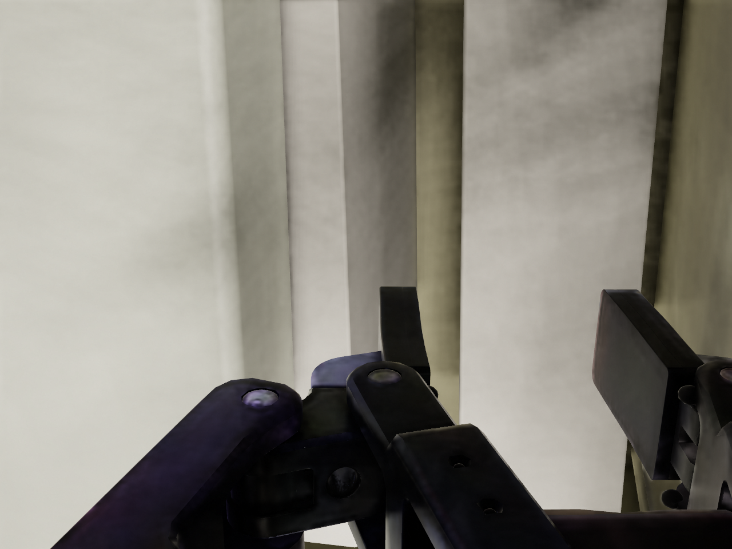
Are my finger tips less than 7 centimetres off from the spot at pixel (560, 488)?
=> no
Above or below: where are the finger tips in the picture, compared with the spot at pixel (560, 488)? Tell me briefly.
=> The finger tips appear above the spot at pixel (560, 488) in the picture.
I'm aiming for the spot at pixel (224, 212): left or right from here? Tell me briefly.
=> The spot at pixel (224, 212)? left.
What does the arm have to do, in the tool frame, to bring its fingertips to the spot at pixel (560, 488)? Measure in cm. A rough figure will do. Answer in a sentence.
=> It's 5 centimetres right, 12 centimetres down and 11 centimetres forward in the gripper's frame.
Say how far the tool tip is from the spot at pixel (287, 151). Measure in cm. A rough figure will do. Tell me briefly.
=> 15 centimetres, roughly.
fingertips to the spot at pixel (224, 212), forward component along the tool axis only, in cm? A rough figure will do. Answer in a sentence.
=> I'd say 8 centimetres.
